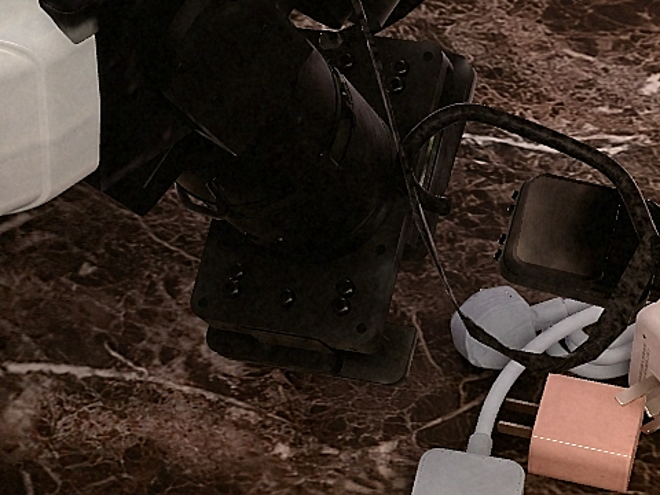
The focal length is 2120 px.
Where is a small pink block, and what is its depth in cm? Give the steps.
Location: (598, 435)
Endpoints: (558, 479), (579, 378)
Apparent size = √((579 − 558)² + (479 − 378)²) = 103 px
Physical size ≈ 4.4 cm
Distance = focal length × physical size / apparent size = 2120 × 4.4 / 103 = 90.6 cm
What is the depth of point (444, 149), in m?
0.689
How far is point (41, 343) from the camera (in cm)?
93.5
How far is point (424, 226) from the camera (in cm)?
57.1
